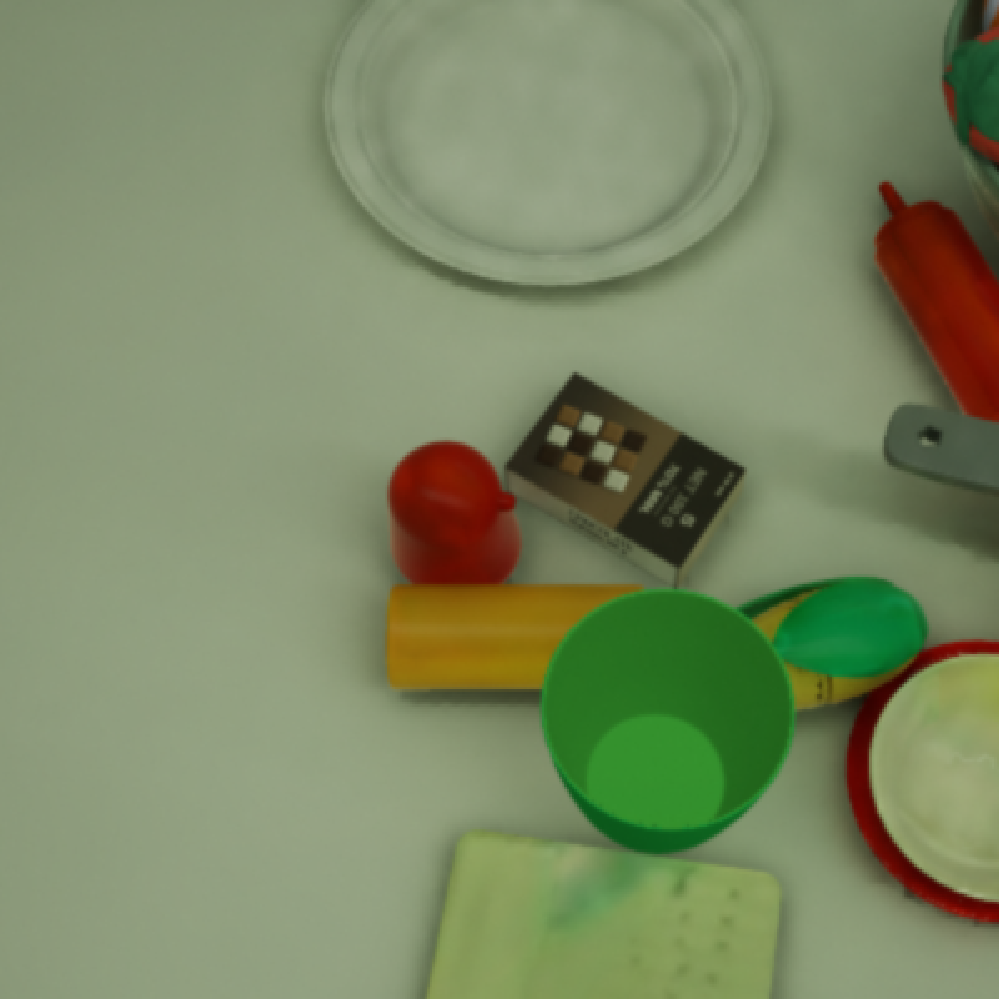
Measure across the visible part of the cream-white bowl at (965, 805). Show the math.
Physical size ≈ 8.1 cm
Opposite edges: (995, 654), (995, 901)
Size in the image = 901 - 654 = 247 px
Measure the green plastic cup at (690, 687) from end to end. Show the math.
Physical size ≈ 7.9 cm
Opposite edges: (574, 803), (754, 624)
Size in the image = √((754 - 574)² + (803 - 624)²) = 254 px
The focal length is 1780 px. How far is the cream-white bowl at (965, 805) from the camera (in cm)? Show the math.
Depth = focal length · physical size / size in the image = 1780 · 8.1 / 247 = 58.4 cm
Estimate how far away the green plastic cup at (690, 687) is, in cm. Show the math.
Depth = focal length · physical size / size in the image = 1780 · 7.9 / 254 = 55.4 cm
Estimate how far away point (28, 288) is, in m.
0.69
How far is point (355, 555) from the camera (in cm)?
64.3
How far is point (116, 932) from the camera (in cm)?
58.2
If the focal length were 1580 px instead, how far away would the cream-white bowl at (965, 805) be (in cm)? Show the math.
Depth = focal length · physical size / size in the image = 1580 · 8.1 / 247 = 51.8 cm
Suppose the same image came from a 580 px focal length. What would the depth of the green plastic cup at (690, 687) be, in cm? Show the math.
Depth = focal length · physical size / size in the image = 580 · 7.9 / 254 = 18.0 cm
